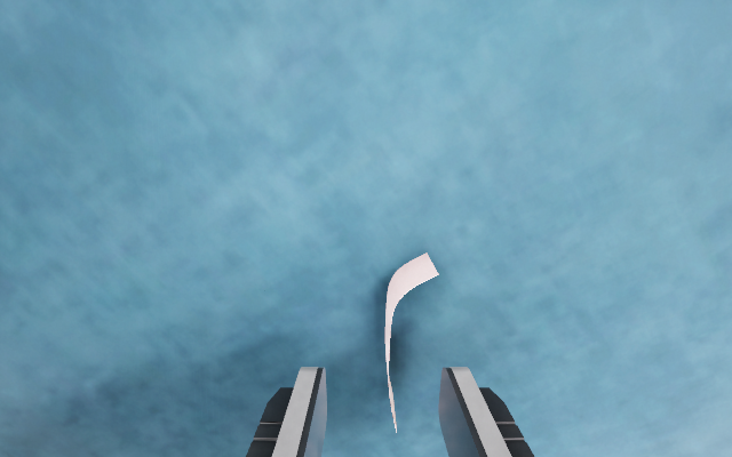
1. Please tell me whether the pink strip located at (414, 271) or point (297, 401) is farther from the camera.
The pink strip located at (414, 271).
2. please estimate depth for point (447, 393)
0.081 metres.
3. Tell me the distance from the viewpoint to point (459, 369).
0.082 metres.
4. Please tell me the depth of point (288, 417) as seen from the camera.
0.067 metres.
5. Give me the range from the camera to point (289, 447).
0.061 metres.
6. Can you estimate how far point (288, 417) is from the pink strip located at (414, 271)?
0.055 metres.
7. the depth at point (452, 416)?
0.077 metres.
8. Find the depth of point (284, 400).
0.076 metres.
